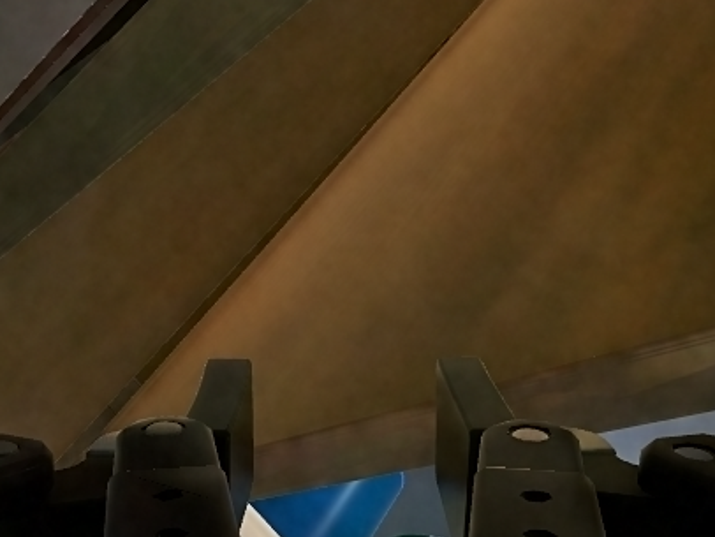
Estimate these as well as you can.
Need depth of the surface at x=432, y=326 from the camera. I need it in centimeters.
26.4 centimeters

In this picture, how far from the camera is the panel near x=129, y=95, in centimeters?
21.5 centimeters

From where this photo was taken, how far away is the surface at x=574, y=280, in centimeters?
23.0 centimeters

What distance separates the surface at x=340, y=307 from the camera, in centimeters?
33.0 centimeters

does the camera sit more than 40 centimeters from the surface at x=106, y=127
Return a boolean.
false

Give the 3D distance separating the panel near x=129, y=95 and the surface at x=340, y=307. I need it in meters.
0.131 meters

